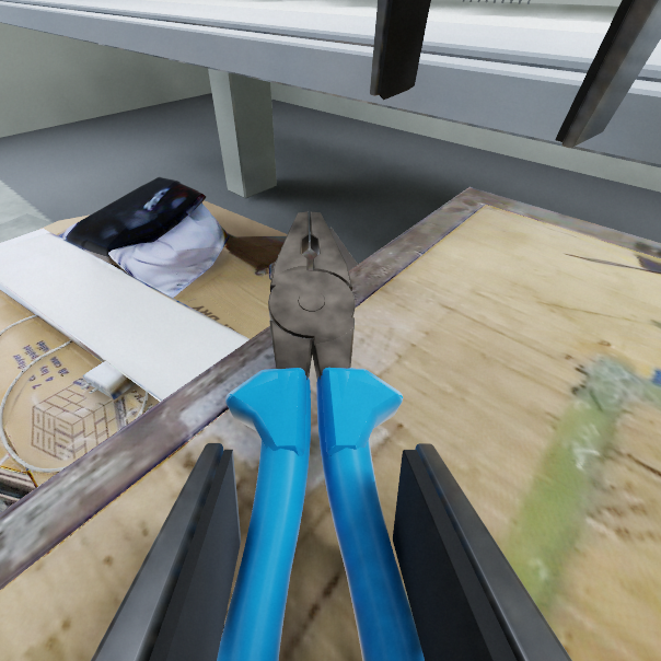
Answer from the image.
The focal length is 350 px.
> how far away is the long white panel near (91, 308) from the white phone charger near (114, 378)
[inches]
5.8 inches.
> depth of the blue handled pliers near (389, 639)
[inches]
2.8 inches.
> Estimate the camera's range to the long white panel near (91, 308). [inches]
18.9 inches.
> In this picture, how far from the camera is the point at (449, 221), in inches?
10.1 inches.
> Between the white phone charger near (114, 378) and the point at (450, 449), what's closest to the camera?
The point at (450, 449).
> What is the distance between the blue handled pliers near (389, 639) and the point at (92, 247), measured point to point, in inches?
26.7 inches.
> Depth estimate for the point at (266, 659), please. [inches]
2.6 inches.
